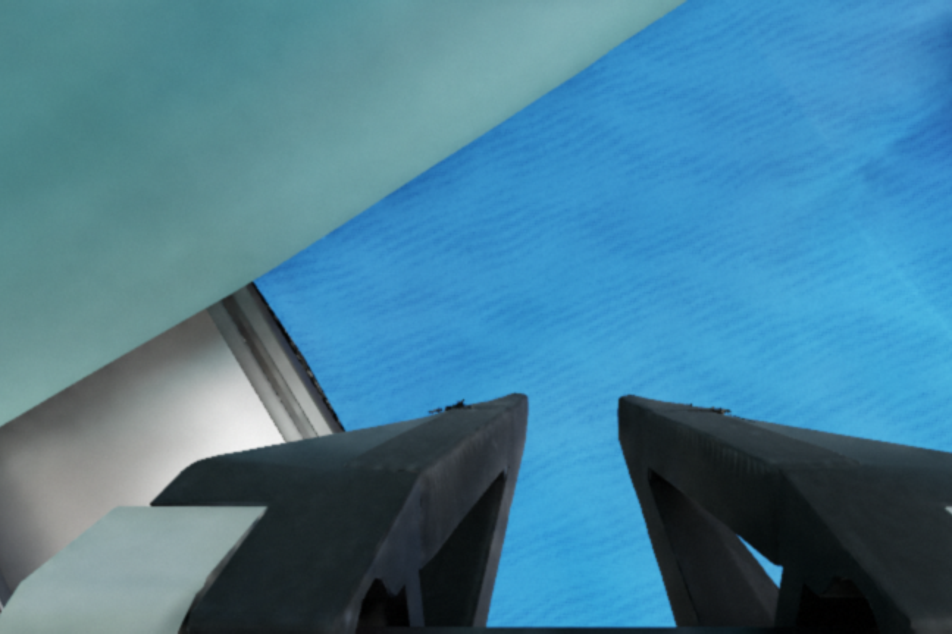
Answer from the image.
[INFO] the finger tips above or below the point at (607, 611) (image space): above
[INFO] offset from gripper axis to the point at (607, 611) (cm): right 1.9 and down 13.1
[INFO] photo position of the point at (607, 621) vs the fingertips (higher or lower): lower
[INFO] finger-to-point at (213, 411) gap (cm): 20.5
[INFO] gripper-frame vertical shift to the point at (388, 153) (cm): up 5.0
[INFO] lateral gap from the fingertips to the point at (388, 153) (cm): left 7.3
